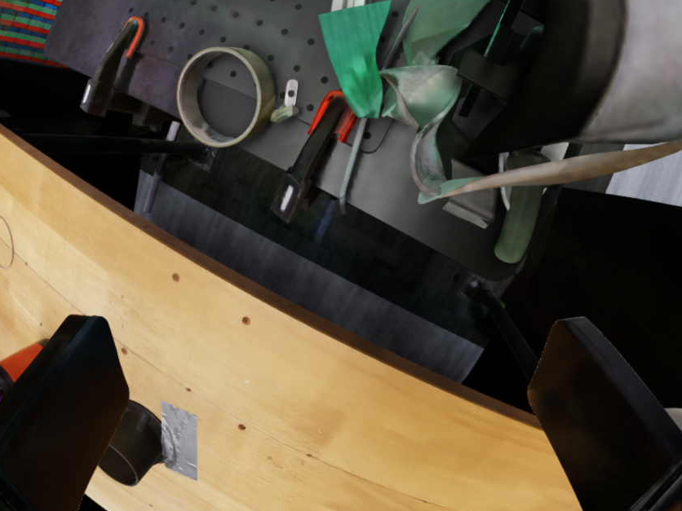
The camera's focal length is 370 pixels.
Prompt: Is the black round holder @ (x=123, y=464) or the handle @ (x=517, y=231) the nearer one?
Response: Going with the handle.

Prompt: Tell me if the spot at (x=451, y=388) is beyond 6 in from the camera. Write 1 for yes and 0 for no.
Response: 1

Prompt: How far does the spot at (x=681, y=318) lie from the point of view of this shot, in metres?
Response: The camera is 0.411 m from the spot at (x=681, y=318).

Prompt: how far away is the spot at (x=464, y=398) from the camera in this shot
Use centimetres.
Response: 31.2 cm.

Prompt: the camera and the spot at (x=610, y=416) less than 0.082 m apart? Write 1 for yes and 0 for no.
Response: 1

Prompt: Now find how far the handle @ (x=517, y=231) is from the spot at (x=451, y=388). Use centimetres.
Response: Roughly 15.8 cm in a straight line.

